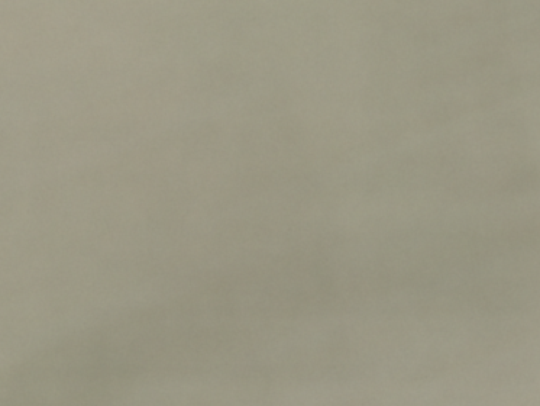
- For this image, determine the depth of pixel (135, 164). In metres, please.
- Approx. 0.091 meters.
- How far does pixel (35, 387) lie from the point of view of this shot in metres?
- Approx. 0.087 meters.
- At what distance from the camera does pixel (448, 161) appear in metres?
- Approx. 0.090 meters.
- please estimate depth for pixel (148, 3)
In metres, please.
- Approx. 0.093 meters.
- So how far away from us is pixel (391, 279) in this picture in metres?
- Approx. 0.089 meters.
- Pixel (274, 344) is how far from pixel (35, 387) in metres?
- Approx. 0.017 meters.
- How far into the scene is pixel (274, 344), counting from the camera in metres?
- Approx. 0.088 meters.
